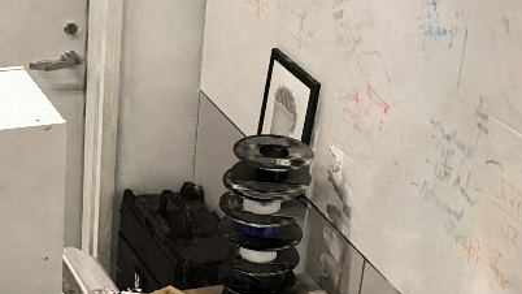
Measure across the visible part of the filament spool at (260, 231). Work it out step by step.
Real size ≈ 20.3 cm
Endpoints: (219, 228), (301, 235)
Size in pixels = √((301 - 219)² + (235 - 228)²) = 82 px
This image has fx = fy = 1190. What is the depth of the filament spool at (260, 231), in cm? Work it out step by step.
Distance from the camera = focal length × real size / size in pixels = 1190 × 20.3 / 82 = 294.6 cm
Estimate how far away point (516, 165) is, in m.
2.304
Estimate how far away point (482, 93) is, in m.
2.381
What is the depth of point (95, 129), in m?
3.807
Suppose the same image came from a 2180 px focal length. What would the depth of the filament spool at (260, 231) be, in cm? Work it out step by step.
Distance from the camera = focal length × real size / size in pixels = 2180 × 20.3 / 82 = 539.7 cm
